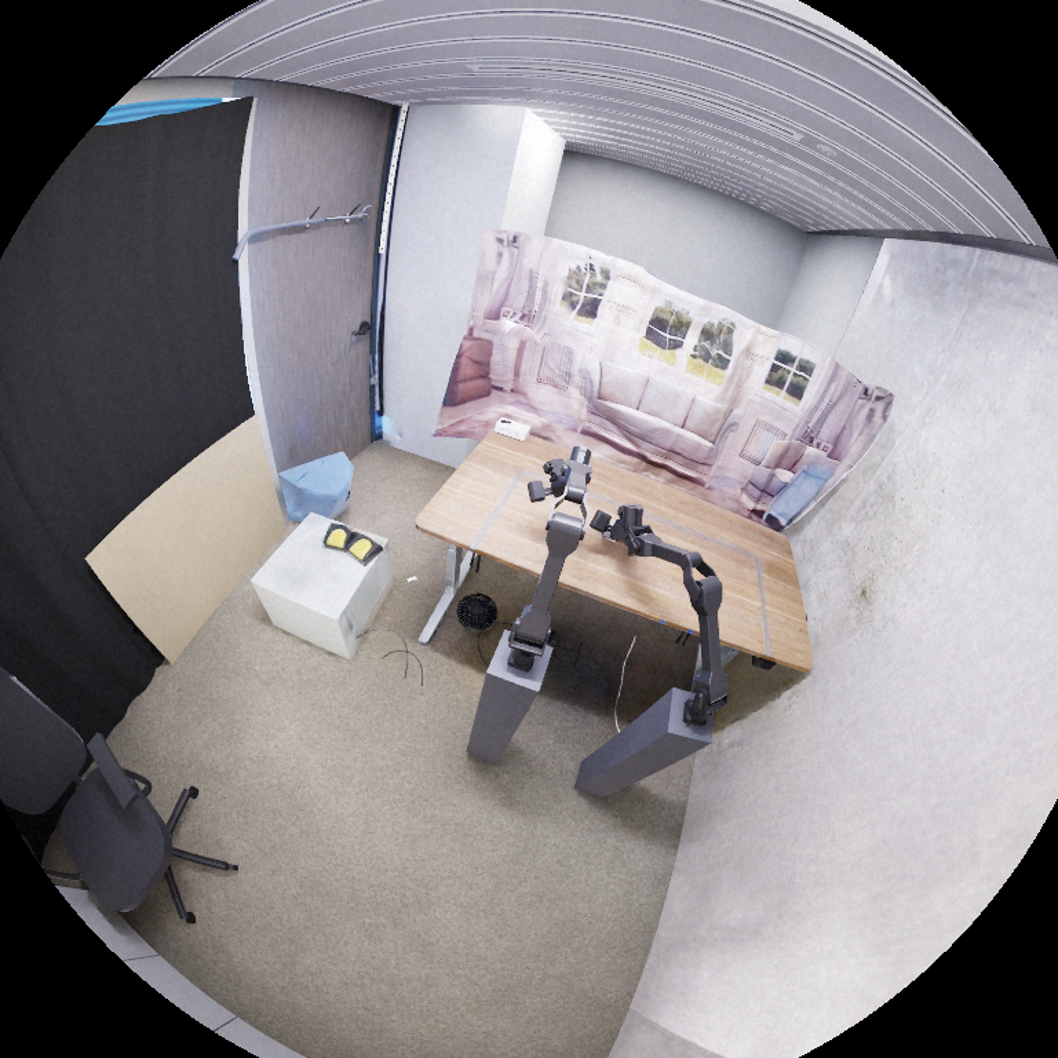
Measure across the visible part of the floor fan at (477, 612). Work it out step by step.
Actual span ~ 20.5 cm
Endpoints: (457, 612), (497, 612)
Span in the image = 497 - 457 = 40 px
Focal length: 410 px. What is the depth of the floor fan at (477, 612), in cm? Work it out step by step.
Distance = focal length * actual span / span in the image = 410 * 20.5 / 40 = 210.1 cm
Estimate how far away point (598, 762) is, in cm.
138.6
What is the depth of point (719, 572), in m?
1.40
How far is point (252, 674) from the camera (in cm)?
156.3
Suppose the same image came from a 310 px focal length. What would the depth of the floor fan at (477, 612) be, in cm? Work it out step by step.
Distance = focal length * actual span / span in the image = 310 * 20.5 / 40 = 158.9 cm
